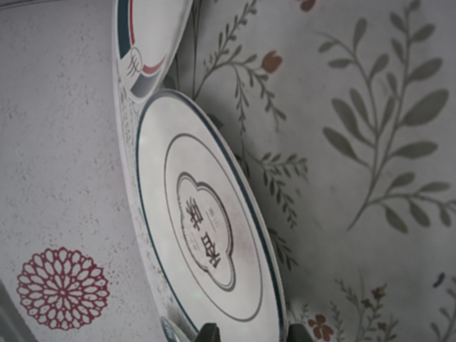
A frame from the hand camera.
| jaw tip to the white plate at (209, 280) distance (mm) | 86 |
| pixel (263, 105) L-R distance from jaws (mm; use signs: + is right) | +4 |
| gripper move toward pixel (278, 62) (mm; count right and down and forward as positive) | +9, -95, +34 |
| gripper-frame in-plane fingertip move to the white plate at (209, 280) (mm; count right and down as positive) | -31, +35 |
